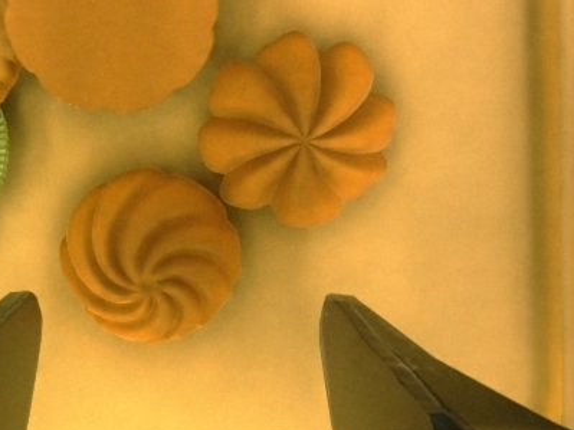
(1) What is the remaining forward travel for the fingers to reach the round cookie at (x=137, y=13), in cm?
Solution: About 4.6 centimetres.
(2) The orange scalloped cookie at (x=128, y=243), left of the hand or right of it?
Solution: Left.
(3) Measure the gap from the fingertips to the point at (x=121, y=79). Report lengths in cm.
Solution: About 4.6 centimetres.
